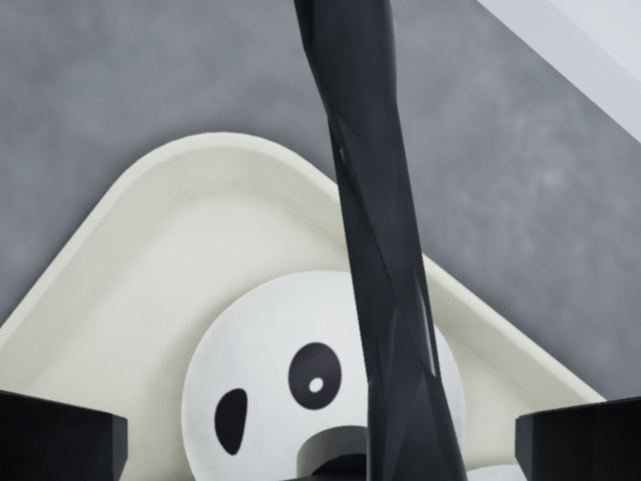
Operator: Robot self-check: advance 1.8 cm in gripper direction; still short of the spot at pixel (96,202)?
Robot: yes
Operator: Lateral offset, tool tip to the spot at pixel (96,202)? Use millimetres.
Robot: left: 61 mm
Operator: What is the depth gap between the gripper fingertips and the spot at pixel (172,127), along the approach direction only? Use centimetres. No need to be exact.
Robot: 4 cm
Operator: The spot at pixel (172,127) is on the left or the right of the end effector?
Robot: left
